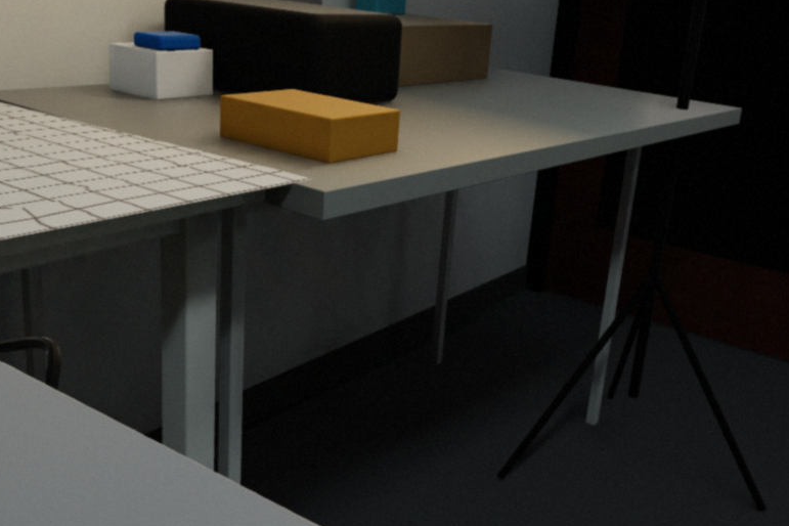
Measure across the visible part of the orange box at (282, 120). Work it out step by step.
Physical size ≈ 22.1 cm
Edges: (220, 108), (398, 143)
Size in the image = sqrt((398 - 220)^2 + (143 - 108)^2) = 181 px
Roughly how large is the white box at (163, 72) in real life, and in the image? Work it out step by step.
Physical size ≈ 15.3 cm
Edges: (109, 68), (212, 76)
Size in the image = sqrt((212 - 109)^2 + (76 - 68)^2) = 103 px
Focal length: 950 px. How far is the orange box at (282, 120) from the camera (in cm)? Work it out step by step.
Distance from the camera = focal length * physical size / size in the image = 950 * 22.1 / 181 = 116.0 cm
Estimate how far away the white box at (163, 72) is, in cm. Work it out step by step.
Distance from the camera = focal length * physical size / size in the image = 950 * 15.3 / 103 = 141.1 cm
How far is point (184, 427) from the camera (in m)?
1.085
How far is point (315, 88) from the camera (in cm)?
139.8
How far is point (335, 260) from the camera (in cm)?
218.4
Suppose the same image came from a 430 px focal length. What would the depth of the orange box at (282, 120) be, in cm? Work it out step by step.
Distance from the camera = focal length * physical size / size in the image = 430 * 22.1 / 181 = 52.5 cm
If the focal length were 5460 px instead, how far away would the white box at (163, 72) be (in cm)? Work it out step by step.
Distance from the camera = focal length * physical size / size in the image = 5460 * 15.3 / 103 = 811.0 cm
